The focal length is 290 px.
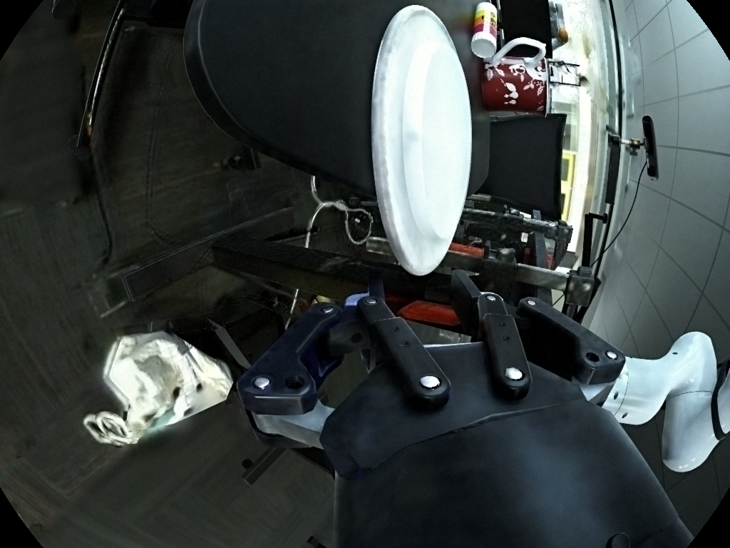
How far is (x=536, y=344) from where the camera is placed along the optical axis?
4.95 inches

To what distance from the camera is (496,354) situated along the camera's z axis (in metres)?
0.082

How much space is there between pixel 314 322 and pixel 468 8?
1.297ft

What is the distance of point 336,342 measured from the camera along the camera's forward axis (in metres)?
0.121

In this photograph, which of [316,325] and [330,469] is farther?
[316,325]

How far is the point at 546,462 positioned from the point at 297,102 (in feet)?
0.332

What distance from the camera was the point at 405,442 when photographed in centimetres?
6.2

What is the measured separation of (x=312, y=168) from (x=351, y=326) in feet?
0.214

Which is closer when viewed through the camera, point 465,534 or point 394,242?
point 465,534

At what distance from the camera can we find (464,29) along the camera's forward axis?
22.4 centimetres

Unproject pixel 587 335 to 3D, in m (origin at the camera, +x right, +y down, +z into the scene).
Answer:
(0.090, 0.025, 0.092)

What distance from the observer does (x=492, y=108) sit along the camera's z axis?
35.0 cm

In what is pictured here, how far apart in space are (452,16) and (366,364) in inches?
11.54

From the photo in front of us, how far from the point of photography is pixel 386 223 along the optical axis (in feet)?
0.442

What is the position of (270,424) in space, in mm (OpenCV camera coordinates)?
(-29, 46, 77)

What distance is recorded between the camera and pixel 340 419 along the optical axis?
70mm

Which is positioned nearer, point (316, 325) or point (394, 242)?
point (316, 325)
